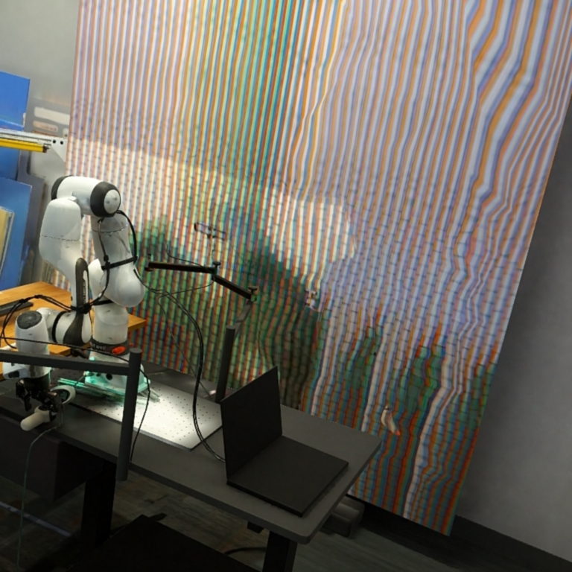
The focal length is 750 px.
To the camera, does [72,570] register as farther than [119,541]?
No

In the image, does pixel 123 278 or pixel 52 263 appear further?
pixel 123 278

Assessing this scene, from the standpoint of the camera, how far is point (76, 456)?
2305mm

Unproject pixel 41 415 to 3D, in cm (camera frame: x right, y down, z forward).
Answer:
(-72.9, 38.5, 222.6)

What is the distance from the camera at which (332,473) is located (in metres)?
2.215

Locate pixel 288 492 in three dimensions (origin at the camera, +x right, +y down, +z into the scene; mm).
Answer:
(7, 575, 2079)

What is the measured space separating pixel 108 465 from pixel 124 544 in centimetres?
32.6

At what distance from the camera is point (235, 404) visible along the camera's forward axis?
211.5cm

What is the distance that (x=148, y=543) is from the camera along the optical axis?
8.763 feet

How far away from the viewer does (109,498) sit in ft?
8.522

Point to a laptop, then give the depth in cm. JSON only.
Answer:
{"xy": [300, 470], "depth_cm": 220.1}

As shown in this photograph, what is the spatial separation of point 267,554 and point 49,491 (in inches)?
27.14

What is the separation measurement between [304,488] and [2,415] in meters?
0.960

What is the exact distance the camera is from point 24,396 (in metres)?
2.209

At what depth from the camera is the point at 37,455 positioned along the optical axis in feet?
7.398

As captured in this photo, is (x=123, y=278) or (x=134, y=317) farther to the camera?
(x=134, y=317)

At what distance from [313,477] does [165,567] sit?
0.752m

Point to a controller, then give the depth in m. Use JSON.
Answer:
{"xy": [29, 423], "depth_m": 2.177}

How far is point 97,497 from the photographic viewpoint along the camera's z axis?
8.366 ft
